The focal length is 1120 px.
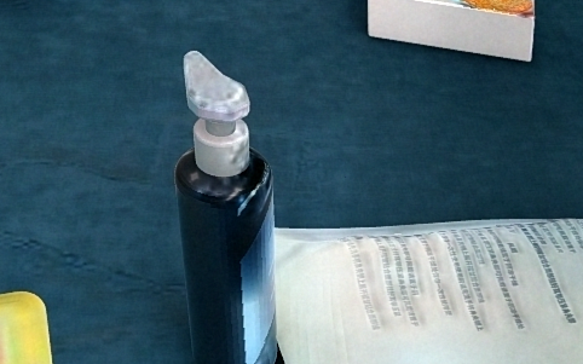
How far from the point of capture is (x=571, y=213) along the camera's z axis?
2.365 ft

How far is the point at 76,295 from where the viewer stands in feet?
2.091

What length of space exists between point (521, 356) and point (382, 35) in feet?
1.206

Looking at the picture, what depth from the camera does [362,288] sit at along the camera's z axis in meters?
0.589

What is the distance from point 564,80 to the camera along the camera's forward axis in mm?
841

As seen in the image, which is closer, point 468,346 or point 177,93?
point 468,346

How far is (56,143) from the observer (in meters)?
0.743

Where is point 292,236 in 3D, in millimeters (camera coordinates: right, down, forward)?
(0, 32, 660)

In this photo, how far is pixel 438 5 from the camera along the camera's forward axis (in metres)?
0.841

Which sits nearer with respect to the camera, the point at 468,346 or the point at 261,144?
the point at 468,346

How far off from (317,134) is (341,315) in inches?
8.56

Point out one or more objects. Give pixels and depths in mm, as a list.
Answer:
- dark pump bottle (230, 310): 552 mm

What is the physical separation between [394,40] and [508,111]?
4.58 inches

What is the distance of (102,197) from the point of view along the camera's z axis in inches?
27.72

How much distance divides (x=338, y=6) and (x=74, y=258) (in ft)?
1.140

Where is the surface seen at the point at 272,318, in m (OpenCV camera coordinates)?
(-0.010, 0.071, 0.578)

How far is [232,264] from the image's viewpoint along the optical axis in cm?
53.1

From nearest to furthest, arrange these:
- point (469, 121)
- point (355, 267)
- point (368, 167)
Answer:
point (355, 267) < point (368, 167) < point (469, 121)
